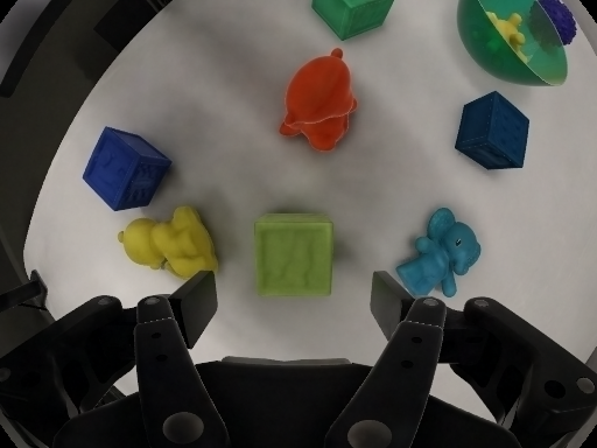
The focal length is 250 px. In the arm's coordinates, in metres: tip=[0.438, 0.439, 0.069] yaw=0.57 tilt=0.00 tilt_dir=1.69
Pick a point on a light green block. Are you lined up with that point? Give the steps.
Light green block: at (281, 272)
Where the gripper would land: (294, 259)
Gap right in the picture ≈ -0.009 m
Gap up in the picture ≈ -0.010 m
Picture right, in the arm's axes = (cos(yaw), sin(yaw)) = (cos(0.57), sin(0.57)) = (0.842, 0.540)
Picture up, in the arm's axes = (-sin(yaw), cos(yaw)) = (-0.540, 0.842)
Move = gap right * picture right + gap up * picture up = -0.009 * (0.842, 0.540) + (-0.010) * (-0.540, 0.842) = (-0.002, -0.013) m
Goal = tip + move = (0.438, 0.439) + (-0.002, -0.013) = (0.436, 0.426) m
Length of the move = sqrt((-0.002)^2 + (-0.013)^2) = 0.013 m
Lined up (within 0.02 m)? 0.013 < 0.02, so yes
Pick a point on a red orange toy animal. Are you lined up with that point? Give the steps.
Red orange toy animal: at (322, 88)
Where the gripper would land: (294, 259)
Gap right in the picture ≈ 0.017 m
Gap up in the picture ≈ 0.108 m
Picture right, in the arm's axes = (cos(yaw), sin(yaw)) = (cos(0.57), sin(0.57)) = (0.842, 0.540)
Picture up, in the arm's axes = (-sin(yaw), cos(yaw)) = (-0.540, 0.842)
Move = gap right * picture right + gap up * picture up = 0.017 * (0.842, 0.540) + 0.108 * (-0.540, 0.842) = (-0.044, 0.100) m
Goal = tip + move = (0.438, 0.439) + (-0.044, 0.100) = (0.394, 0.539) m
Length of the move = sqrt((-0.044)^2 + 0.100^2) = 0.109 m
Lined up (within 0.02 m)? 0.109 >= 0.02, so no
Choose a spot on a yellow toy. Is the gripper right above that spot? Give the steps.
Yellow toy: at (192, 238)
Where the gripper would land: (294, 259)
Gap right in the picture ≈ -0.084 m
Gap up in the picture ≈ 0.008 m
Picture right, in the arm's axes = (cos(yaw), sin(yaw)) = (cos(0.57), sin(0.57)) = (0.842, 0.540)
Picture up, in the arm's axes = (-sin(yaw), cos(yaw)) = (-0.540, 0.842)
Move = gap right * picture right + gap up * picture up = -0.084 * (0.842, 0.540) + 0.008 * (-0.540, 0.842) = (-0.075, -0.039) m
Goal = tip + move = (0.438, 0.439) + (-0.075, -0.039) = (0.363, 0.400) m
Length of the move = sqrt((-0.075)^2 + (-0.039)^2) = 0.085 m
Lined up (within 0.02 m)? 0.085 >= 0.02, so no
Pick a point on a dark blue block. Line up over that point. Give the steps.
Dark blue block: at (489, 128)
Where the gripper would land: (294, 259)
Gap right in the picture ≈ 0.165 m
Gap up in the picture ≈ 0.105 m
Picture right, in the arm's axes = (cos(yaw), sin(yaw)) = (cos(0.57), sin(0.57)) = (0.842, 0.540)
Picture up, in the arm's axes = (-sin(yaw), cos(yaw)) = (-0.540, 0.842)
Move = gap right * picture right + gap up * picture up = 0.165 * (0.842, 0.540) + 0.105 * (-0.540, 0.842) = (0.082, 0.178) m
Goal = tip + move = (0.438, 0.439) + (0.082, 0.178) = (0.520, 0.617) m
Length of the move = sqrt(0.082^2 + 0.178^2) = 0.196 m
Lined up before the move (within 0.02 m)? 0.196 >= 0.02, so no
